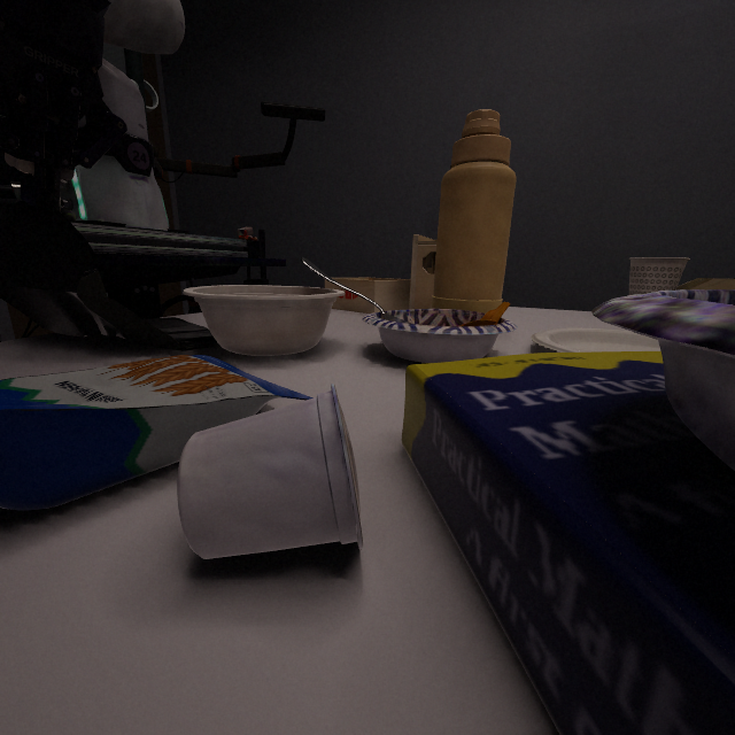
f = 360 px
How far away does the tan bottle @ (467, 213) sit from the point where this was shot? Answer: 426 mm.
Can you tell me which is farther away, the white bowl @ (241, 331) or pixel (511, 136)? Answer: Pixel (511, 136).
Need depth of the small white cup @ (312, 485) from the camera. Answer: 93 mm.
Compare the depth of pixel (190, 671) and pixel (308, 199); which is closer to the camera? Answer: Pixel (190, 671).
Work out how far the tan bottle @ (467, 213) is from pixel (131, 699). Answer: 462 mm.
